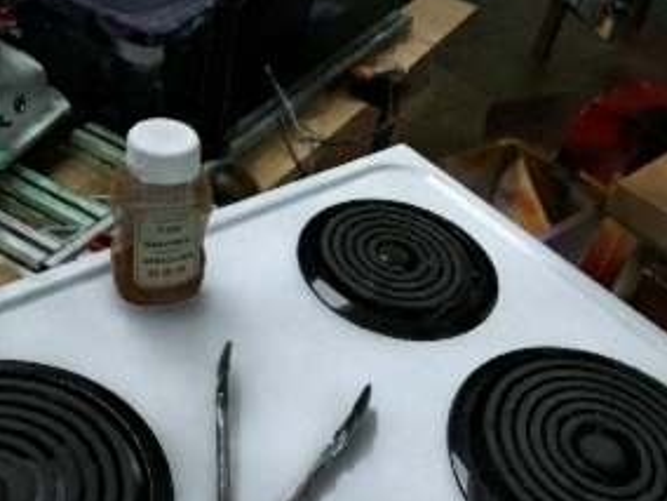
[request] What's the camera's distance to the ketchup bottle at x=146, y=264?
[reply] roughly 632 mm
[request] Not the pixel distance, the real one: how far is the ketchup bottle at x=146, y=264 from pixel x=254, y=29?
[reply] roughly 631 mm
[request] I need the actual distance from pixel x=27, y=403 to pixel x=477, y=224, not the on-screen one.
[reply] roughly 473 mm
[request] Distance of pixel x=292, y=481 from the lens?
[reply] roughly 558 mm
